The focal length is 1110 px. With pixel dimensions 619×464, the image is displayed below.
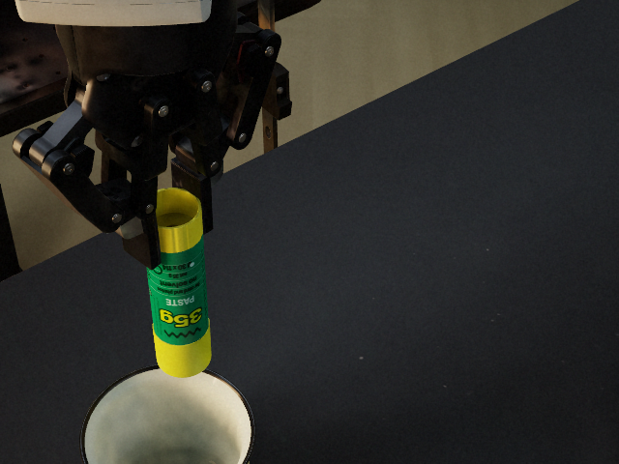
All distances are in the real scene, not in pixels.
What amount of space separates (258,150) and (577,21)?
1032 millimetres

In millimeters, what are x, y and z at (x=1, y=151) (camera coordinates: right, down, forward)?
(-555, -145, 1999)

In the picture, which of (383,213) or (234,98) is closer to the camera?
(234,98)

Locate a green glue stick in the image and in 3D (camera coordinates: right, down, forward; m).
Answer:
[182,321], at (-0.066, 0.046, 0.573)

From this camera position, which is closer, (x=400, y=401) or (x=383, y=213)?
(x=400, y=401)

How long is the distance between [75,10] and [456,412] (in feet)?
1.481

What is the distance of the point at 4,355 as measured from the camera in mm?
751

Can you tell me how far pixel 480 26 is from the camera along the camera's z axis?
2.316 metres

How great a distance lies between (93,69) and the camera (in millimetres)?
442

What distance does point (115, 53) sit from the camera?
17.02 inches

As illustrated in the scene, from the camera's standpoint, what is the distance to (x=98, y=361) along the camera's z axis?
75.0 centimetres

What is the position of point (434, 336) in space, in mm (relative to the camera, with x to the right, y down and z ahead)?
(87, 73, 774)

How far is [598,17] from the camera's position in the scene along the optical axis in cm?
105.5

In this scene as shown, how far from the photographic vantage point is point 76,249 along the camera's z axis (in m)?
0.822

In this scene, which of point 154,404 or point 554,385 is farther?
point 554,385

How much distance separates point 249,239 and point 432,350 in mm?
167

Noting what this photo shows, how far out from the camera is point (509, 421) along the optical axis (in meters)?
0.725

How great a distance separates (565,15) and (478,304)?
0.385 m
